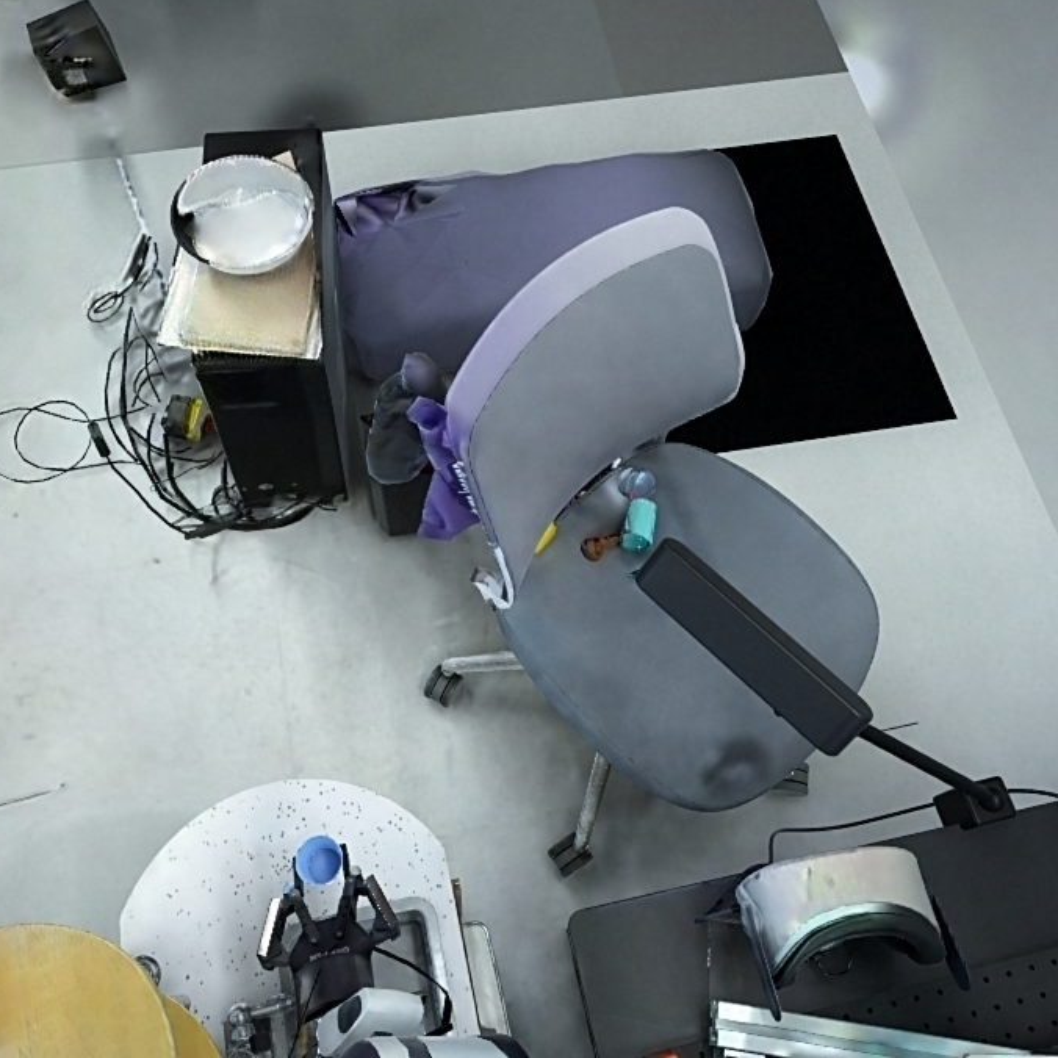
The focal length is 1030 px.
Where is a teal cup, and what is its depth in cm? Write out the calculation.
Pixel: (637, 529)
Opposite edges: (632, 550), (649, 499)
Apparent span = sqrt((649 - 632)^2 + (550 - 499)^2) = 54 px
Real span ≈ 8.1 cm
Distance from the camera = focal length * real span / apparent span = 1030 * 8.1 / 54 = 154.5 cm
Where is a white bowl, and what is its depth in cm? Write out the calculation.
Pixel: (233, 219)
Opposite edges: (170, 214), (314, 214)
Apparent span = 314 - 170 = 144 px
Real span ≈ 22.5 cm
Distance from the camera = focal length * real span / apparent span = 1030 * 22.5 / 144 = 160.9 cm
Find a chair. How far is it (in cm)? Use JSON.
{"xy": [551, 432], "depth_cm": 127.8}
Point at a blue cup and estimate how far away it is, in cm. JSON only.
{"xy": [312, 856], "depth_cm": 111.5}
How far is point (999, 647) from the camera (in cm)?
193.3
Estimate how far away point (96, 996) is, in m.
0.791
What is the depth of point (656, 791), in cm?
140.2
